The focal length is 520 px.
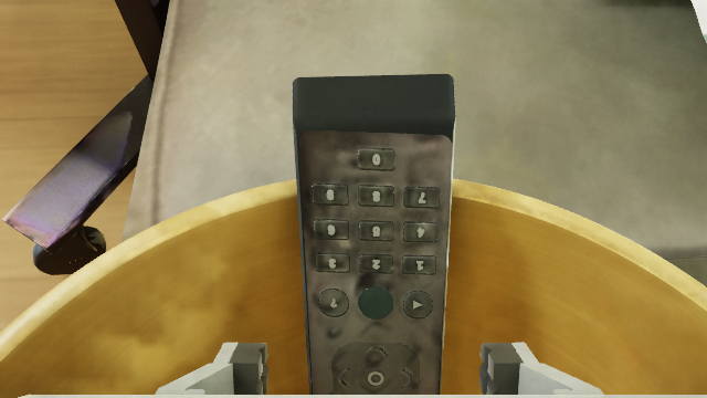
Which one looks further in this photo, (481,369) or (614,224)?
(614,224)

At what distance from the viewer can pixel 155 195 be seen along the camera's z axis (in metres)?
0.30

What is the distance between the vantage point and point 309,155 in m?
0.15

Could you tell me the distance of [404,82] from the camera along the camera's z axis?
0.492ft

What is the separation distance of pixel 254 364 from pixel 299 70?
0.23 metres

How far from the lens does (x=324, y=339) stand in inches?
6.86

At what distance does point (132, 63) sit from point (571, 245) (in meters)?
0.94

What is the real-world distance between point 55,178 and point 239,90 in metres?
0.42

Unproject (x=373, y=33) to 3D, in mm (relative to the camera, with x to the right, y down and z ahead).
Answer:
(14, -115, 365)

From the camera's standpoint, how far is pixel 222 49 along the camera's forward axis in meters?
0.36

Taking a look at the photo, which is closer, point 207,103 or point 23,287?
point 207,103

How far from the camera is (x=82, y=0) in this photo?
1.02 metres

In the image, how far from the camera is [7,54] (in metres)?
0.95

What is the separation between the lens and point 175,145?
1.054 feet

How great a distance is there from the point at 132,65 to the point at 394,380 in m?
0.91

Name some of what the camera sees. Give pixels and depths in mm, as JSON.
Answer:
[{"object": "dark remote control", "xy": [370, 303], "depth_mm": 169}]

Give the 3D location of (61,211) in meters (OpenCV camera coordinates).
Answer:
(-0.348, 0.015, 0.623)

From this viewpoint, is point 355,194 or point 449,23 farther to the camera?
point 449,23
